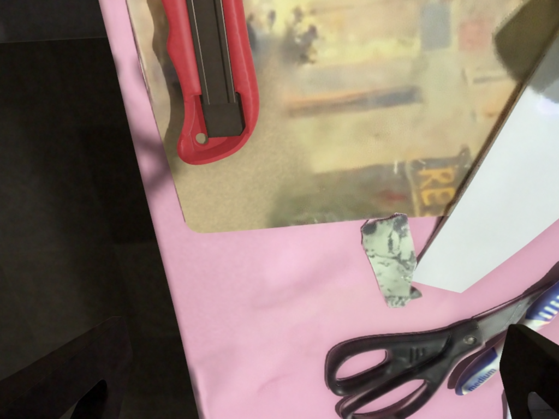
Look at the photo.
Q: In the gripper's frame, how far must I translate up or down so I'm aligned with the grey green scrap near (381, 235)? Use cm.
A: down 7.2
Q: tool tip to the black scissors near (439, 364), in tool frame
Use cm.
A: right 9.5, down 17.6 and forward 17.0
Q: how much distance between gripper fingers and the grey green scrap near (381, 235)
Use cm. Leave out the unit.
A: 19.0
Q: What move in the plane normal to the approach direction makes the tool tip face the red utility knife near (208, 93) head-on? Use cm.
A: left 5.2 and up 2.0
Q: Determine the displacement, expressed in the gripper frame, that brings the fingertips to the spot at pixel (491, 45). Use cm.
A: right 8.7, up 4.2 and forward 16.9
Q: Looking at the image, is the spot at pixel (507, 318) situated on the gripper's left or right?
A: right
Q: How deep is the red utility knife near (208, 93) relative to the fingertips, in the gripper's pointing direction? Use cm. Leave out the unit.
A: 14.8
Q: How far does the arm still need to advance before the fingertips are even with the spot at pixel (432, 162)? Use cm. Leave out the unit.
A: 17.0
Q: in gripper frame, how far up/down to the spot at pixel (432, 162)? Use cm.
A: down 2.3
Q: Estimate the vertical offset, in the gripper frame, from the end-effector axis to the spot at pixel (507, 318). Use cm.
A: down 13.5
